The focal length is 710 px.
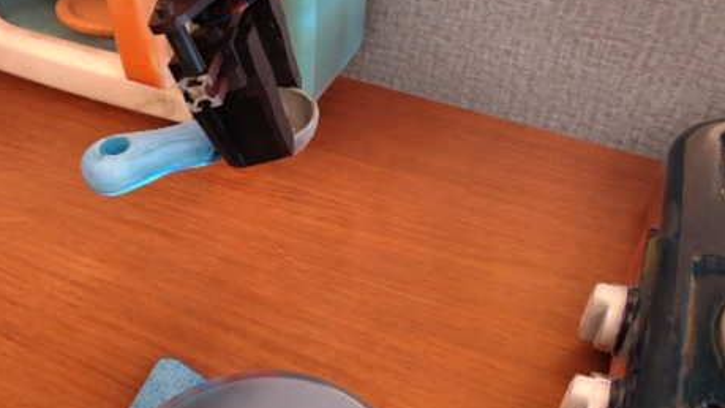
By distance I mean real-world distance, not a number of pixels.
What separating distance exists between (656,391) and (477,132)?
0.721 ft

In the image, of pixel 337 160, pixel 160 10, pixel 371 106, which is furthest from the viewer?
pixel 371 106

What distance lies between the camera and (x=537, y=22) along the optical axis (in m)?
0.394

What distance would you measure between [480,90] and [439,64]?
1.19 inches

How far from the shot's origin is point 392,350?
0.281m

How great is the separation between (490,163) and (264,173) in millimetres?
123

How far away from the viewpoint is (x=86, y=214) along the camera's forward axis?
334 mm

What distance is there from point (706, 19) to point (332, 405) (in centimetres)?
28.1

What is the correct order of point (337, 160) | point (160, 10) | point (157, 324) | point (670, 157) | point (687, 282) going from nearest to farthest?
point (160, 10) < point (687, 282) < point (157, 324) < point (670, 157) < point (337, 160)

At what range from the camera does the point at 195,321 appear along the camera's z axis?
0.940 feet

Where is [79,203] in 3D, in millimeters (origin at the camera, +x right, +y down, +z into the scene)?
(-135, 0, 340)

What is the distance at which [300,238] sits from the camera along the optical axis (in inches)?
13.00

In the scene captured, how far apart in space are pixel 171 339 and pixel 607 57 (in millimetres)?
273

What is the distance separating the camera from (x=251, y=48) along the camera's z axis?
21.6cm

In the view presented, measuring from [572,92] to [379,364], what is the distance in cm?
21.8

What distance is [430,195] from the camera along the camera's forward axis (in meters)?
0.362

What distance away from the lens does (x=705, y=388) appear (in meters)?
0.224

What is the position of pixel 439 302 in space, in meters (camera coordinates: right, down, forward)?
(0.033, 0.042, 0.303)

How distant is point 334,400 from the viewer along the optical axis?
21.6 centimetres

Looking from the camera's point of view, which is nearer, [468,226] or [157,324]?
[157,324]

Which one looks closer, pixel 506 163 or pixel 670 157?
pixel 670 157

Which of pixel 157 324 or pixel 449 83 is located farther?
pixel 449 83

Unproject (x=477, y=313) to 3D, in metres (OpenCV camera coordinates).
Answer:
(0.049, 0.046, 0.299)
